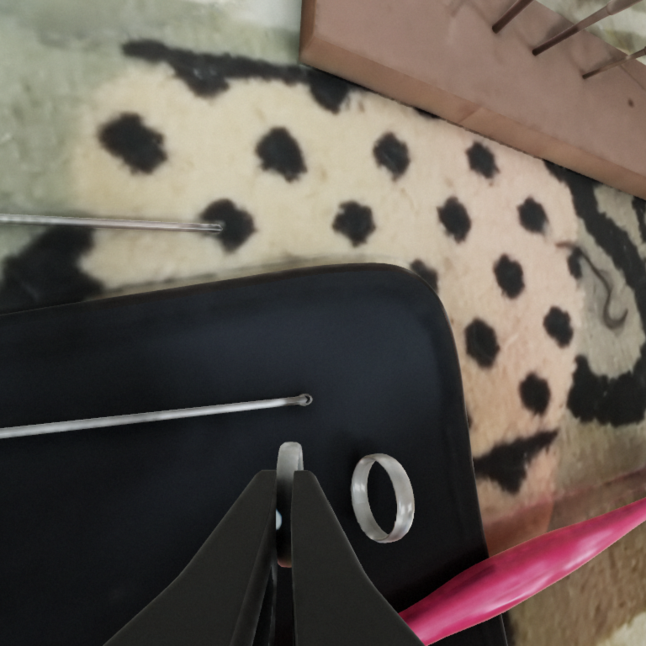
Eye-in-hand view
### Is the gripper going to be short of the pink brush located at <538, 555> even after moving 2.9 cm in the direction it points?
yes

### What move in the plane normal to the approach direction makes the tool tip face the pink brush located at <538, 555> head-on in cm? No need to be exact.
7 cm to the right, 6 cm down

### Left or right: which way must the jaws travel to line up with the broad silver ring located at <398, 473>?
right

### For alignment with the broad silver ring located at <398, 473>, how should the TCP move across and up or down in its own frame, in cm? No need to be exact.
3 cm to the right, 2 cm down

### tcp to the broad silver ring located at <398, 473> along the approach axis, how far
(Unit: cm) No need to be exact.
approx. 3 cm

